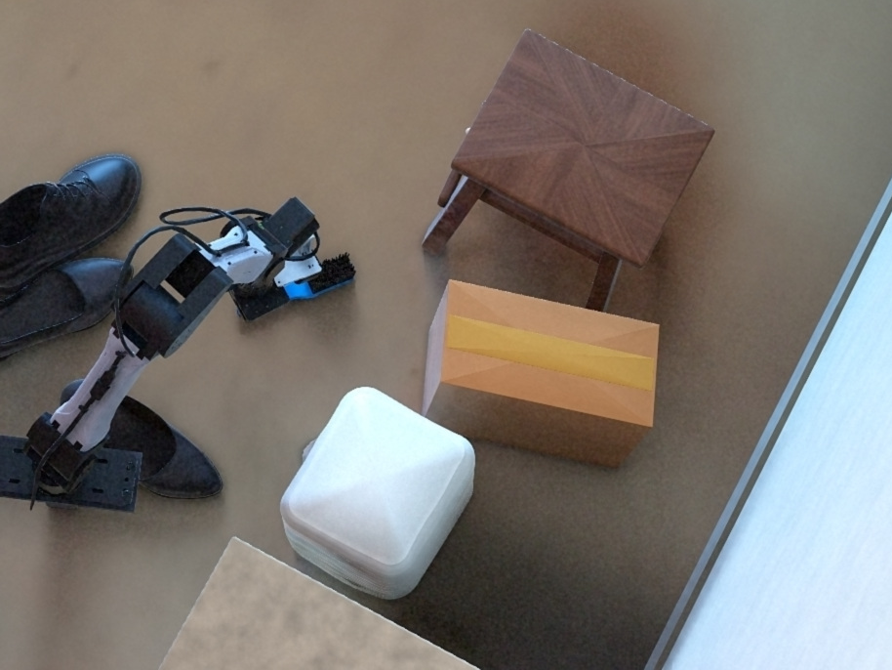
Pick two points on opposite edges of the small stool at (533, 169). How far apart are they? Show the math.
True size ≈ 29.1 cm
Opposite edges: (465, 133), (659, 236)
Size in the image = √((659 − 465)² + (236 − 133)²) = 220 px
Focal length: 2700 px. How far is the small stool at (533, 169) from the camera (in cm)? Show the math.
Distance from the camera = focal length × true size / size in the image = 2700 × 29.1 / 220 = 357.1 cm
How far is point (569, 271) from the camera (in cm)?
389.3
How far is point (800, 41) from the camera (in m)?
4.019
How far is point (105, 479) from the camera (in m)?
3.562
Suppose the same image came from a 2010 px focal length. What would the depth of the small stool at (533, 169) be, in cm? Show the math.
Distance from the camera = focal length × true size / size in the image = 2010 × 29.1 / 220 = 265.9 cm
